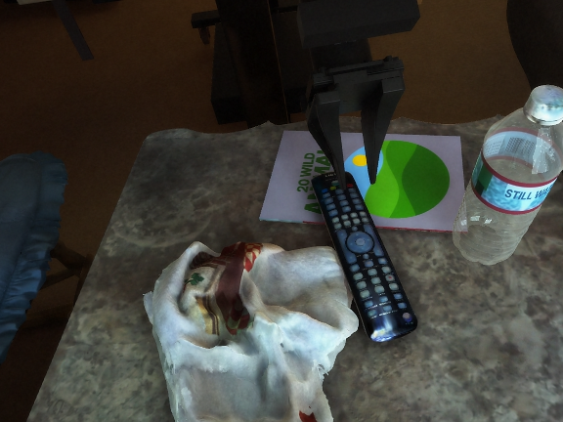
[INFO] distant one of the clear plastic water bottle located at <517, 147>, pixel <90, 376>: pixel <90, 376>
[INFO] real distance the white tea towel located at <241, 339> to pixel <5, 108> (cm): 179.6
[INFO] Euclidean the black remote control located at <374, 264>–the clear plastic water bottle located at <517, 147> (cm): 17.1
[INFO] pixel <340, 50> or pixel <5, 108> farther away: pixel <5, 108>
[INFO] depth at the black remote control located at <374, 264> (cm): 45.7
